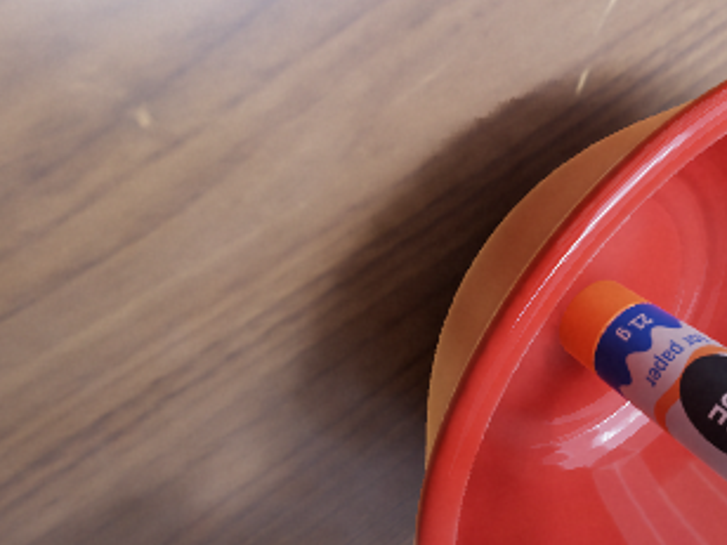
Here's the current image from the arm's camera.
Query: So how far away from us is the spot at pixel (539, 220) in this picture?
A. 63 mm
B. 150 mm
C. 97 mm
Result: C.
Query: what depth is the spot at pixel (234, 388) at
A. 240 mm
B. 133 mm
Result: B.
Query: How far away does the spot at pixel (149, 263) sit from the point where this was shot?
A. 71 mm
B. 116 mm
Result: B.
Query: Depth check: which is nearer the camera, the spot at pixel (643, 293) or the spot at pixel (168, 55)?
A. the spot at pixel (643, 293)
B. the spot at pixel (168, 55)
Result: B.
